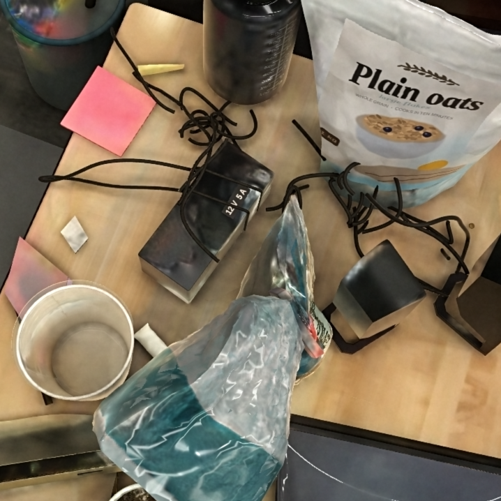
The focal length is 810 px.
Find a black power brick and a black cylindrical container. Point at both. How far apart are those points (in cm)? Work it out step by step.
Black power brick: pixel (227, 208), depth ≈ 78.1 cm
Black cylindrical container: pixel (259, 33), depth ≈ 72.5 cm
Difference across the image ≈ 15.4 cm
Depth difference = 78.1 − 72.5 = 5.6 cm
Straight-line distance = √(difference across the image² + depth difference²) = √(15.4² + 5.6²) = 16.4 cm
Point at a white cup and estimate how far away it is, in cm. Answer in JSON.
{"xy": [75, 327], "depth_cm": 80.0}
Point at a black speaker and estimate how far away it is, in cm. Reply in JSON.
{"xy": [381, 270], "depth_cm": 65.7}
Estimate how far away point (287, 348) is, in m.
0.668
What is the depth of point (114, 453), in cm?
61.3
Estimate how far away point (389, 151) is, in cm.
74.1
